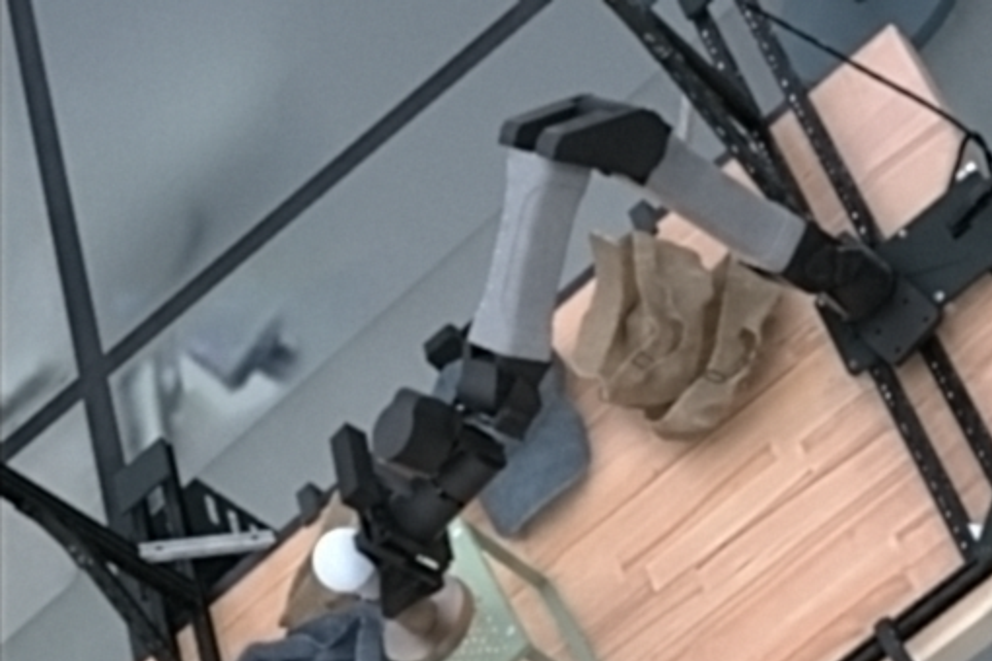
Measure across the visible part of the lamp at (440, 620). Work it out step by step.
Real size ~ 9.9 cm
Opposite edges: (393, 660), (472, 594)
Size in the image = sqrt((472 - 393)**2 + (660 - 594)**2) = 103 px
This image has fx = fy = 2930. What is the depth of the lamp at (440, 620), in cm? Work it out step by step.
Depth = focal length * real size / size in the image = 2930 * 9.9 / 103 = 281.6 cm
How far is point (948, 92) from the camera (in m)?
4.357
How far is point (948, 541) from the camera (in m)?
2.732
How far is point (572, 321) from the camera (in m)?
3.252
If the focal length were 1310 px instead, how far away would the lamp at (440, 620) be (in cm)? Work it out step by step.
Depth = focal length * real size / size in the image = 1310 * 9.9 / 103 = 125.9 cm
